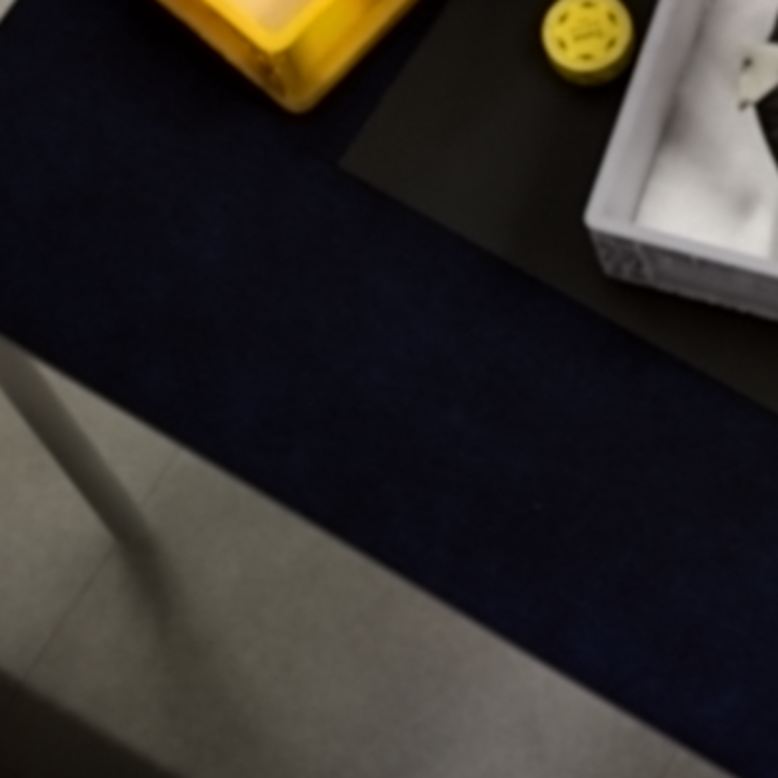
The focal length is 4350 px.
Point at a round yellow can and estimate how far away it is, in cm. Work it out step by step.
Pixel: (577, 48)
Opposite edges: (548, 52), (630, 24)
Apparent span = √((630 − 548)² + (52 − 24)²) = 87 px
True span ≈ 7.2 cm
Depth = focal length × true span / apparent span = 4350 × 7.2 / 87 = 360.0 cm
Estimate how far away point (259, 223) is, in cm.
361.1
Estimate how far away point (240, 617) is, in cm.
429.8
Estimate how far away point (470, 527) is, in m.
3.504
